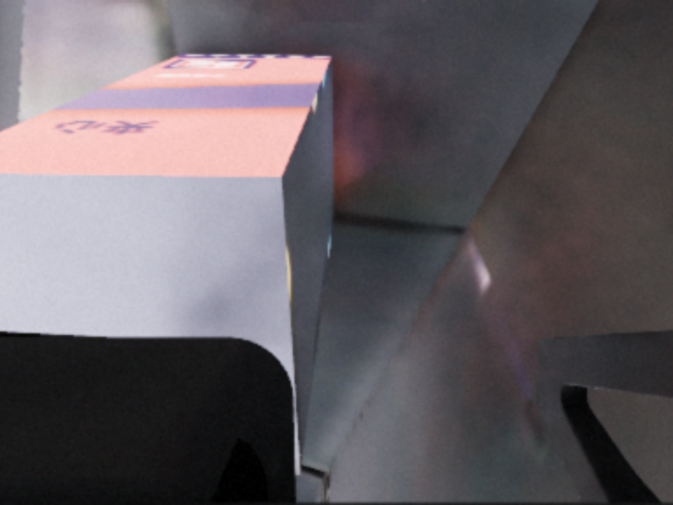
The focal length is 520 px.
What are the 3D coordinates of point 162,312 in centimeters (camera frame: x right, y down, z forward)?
(-4.5, 1.6, 13.7)

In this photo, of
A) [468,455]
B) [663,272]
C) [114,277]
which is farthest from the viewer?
[468,455]

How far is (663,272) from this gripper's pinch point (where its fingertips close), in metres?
0.11

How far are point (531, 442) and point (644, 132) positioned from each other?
5.05 inches

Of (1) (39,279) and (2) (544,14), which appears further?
(2) (544,14)

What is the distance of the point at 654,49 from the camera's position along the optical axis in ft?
0.69

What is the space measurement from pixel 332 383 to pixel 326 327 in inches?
2.13

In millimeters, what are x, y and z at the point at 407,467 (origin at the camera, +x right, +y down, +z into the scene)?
(41, 124, 301)

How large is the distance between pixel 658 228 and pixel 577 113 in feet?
0.34

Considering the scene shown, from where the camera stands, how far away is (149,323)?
0.14 m

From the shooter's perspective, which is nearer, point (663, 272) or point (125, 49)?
point (663, 272)

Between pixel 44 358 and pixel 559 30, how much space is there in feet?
1.01

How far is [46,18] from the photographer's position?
295 millimetres

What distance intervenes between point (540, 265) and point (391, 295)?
0.473ft

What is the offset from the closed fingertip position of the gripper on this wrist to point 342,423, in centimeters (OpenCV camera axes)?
(0.5, 11.3, 30.2)

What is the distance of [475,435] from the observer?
24.0 cm

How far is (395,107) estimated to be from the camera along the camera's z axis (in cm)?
30.7

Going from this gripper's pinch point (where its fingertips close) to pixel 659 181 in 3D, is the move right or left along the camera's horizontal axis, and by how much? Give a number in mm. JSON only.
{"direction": "right", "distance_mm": 115}

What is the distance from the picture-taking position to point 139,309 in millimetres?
137

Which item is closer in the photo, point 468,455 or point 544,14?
point 468,455

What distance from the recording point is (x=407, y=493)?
288 mm

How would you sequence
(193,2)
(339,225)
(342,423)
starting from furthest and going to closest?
(342,423)
(339,225)
(193,2)

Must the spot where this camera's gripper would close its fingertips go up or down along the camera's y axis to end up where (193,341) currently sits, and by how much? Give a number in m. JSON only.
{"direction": "up", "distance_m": 0.020}

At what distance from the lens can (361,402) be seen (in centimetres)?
41.8

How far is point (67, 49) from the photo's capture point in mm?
302

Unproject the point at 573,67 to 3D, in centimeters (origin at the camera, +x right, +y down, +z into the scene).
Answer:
(12.9, -10.0, 27.8)

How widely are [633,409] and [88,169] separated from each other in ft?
0.54
